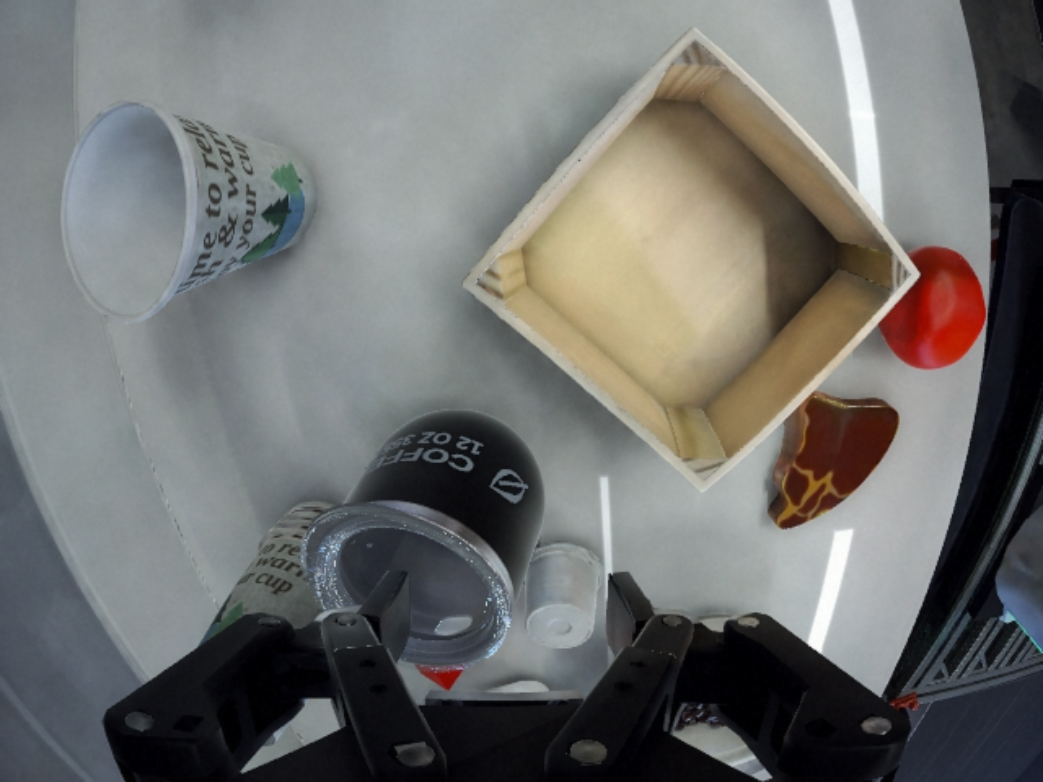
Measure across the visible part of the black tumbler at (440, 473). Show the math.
Real size ≈ 8.1 cm
Endpoints: (387, 438), (539, 538)
Apparent size = √((539 − 387)² + (538 − 438)²) = 182 px
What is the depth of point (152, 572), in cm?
32.1
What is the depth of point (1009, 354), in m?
0.30
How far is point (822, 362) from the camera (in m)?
0.18
